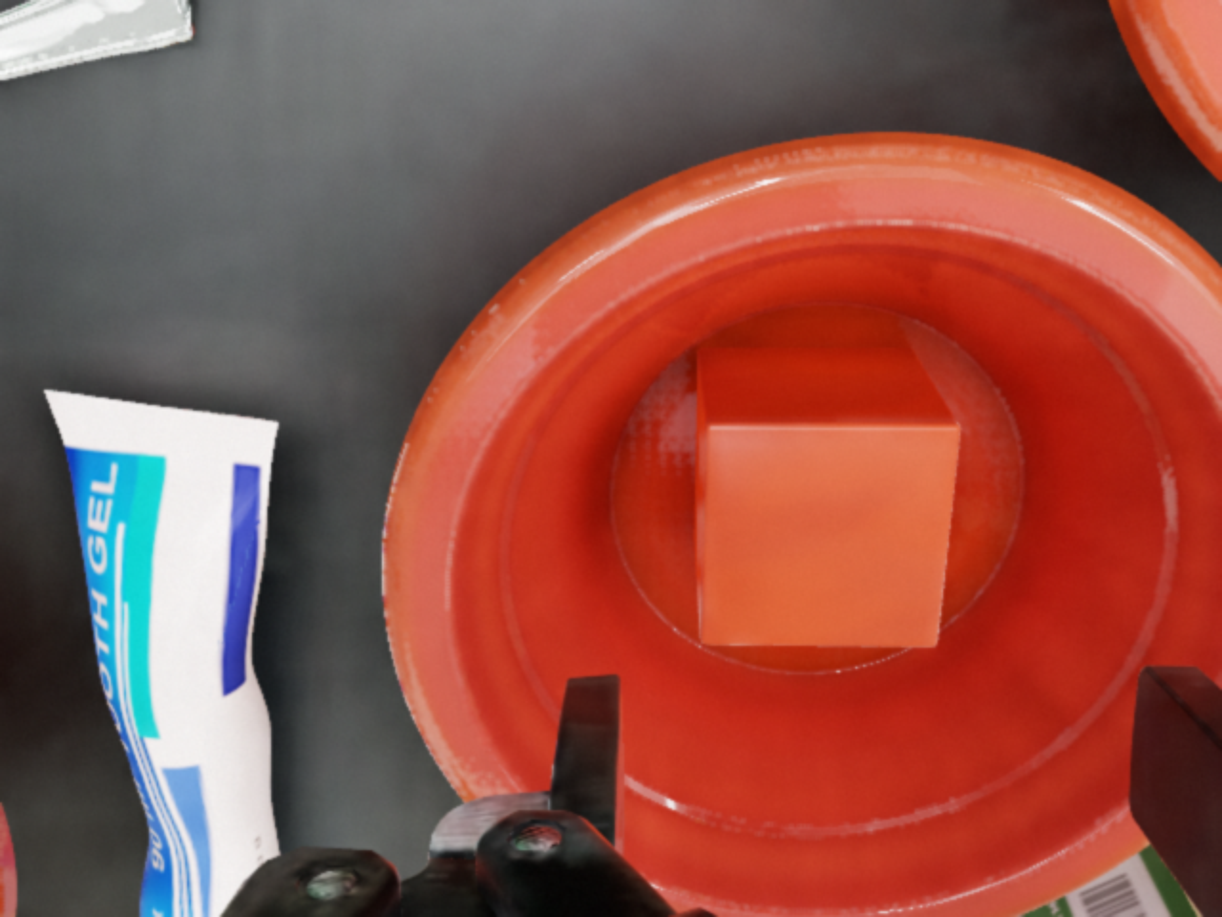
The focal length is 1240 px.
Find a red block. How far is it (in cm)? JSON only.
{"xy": [778, 430], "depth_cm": 22.3}
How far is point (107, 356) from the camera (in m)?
0.273
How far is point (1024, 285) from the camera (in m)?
0.225
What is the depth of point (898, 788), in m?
0.278
